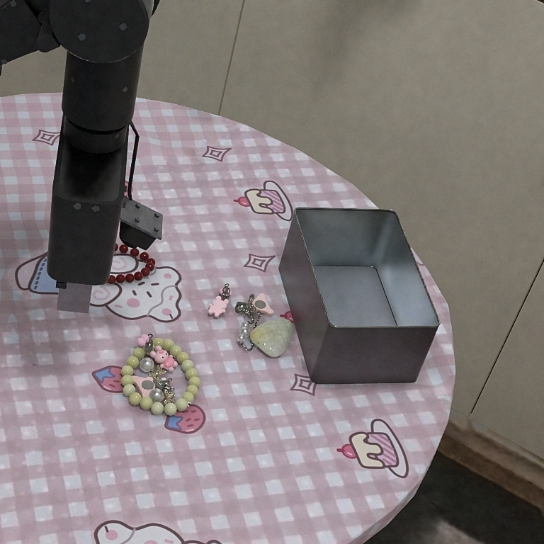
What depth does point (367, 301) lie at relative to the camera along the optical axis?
43.81 inches

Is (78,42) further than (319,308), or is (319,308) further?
(319,308)

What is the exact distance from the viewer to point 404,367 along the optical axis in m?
1.032

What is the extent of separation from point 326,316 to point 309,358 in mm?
56

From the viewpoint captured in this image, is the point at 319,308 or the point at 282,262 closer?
the point at 319,308

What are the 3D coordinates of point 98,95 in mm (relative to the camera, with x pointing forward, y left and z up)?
(797, 111, 113)

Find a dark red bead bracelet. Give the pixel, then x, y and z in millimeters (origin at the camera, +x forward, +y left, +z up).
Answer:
[151, 263], at (1080, 104, 7)

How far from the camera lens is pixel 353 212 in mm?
1098

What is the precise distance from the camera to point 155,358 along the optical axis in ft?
3.276

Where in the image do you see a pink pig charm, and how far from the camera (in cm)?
(146, 341), 100.1 cm

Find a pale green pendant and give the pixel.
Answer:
(273, 346)

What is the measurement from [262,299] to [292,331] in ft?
0.140

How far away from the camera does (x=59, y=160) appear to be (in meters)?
0.818

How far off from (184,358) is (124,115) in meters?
0.257

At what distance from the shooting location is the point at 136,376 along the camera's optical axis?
0.986 meters

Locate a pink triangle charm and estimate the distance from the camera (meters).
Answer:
(142, 387), 0.979 meters

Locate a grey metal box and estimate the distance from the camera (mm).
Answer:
(349, 307), 1102 mm

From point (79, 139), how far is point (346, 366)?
31.4 cm

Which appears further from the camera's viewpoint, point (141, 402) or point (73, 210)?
point (141, 402)

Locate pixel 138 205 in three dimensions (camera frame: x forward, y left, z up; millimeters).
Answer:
(898, 96, 48)

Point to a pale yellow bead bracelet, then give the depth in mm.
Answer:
(173,348), 1011 mm

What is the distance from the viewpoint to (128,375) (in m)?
0.979

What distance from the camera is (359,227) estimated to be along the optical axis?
1112 millimetres
